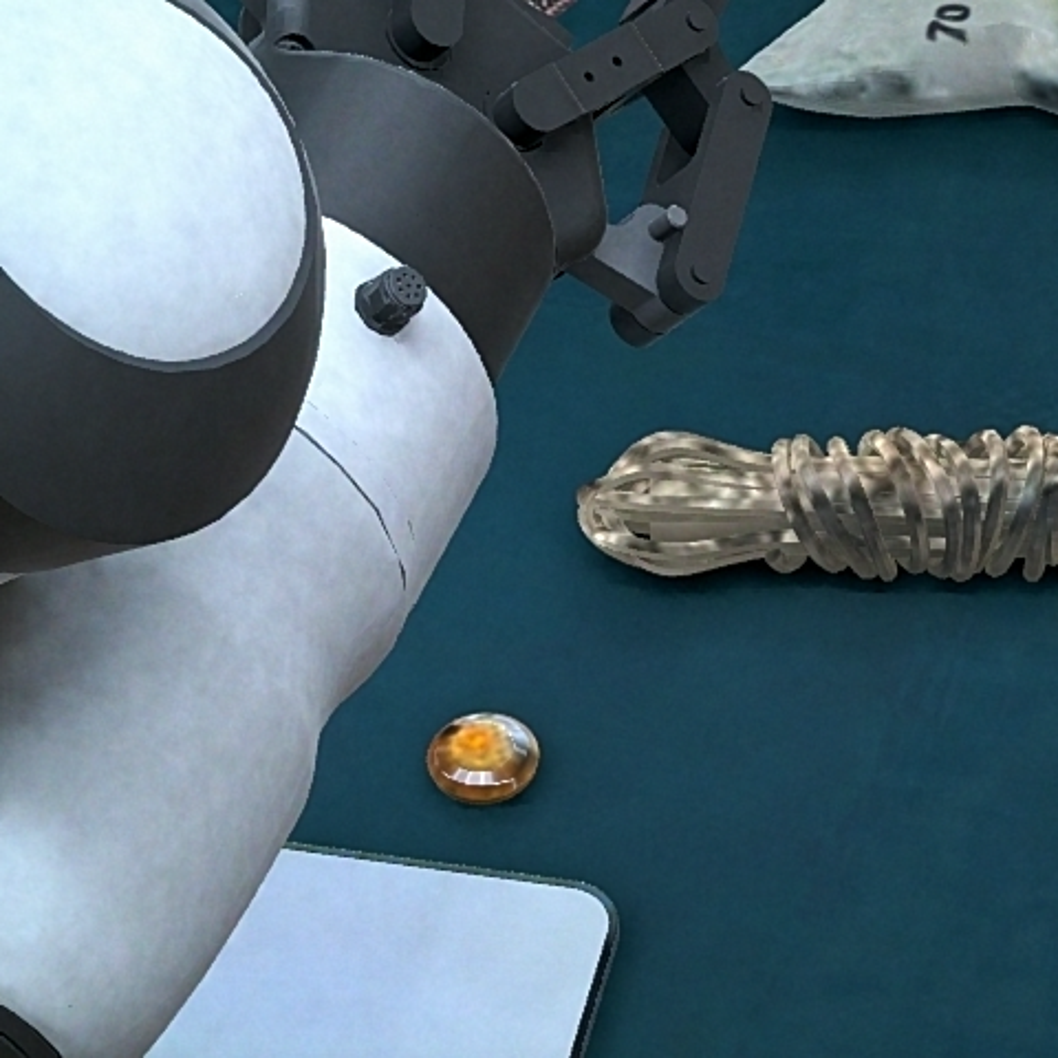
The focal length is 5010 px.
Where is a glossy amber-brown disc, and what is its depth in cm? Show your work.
Location: (486, 754)
Endpoints: (427, 759), (537, 759)
Size in the image = 537 − 427 = 110 px
True size ≈ 2.9 cm
Distance = focal length × true size / size in the image = 5010 × 2.9 / 110 = 132.1 cm
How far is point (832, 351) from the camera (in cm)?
144.6
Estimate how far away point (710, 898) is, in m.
1.314
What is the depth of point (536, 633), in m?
1.378
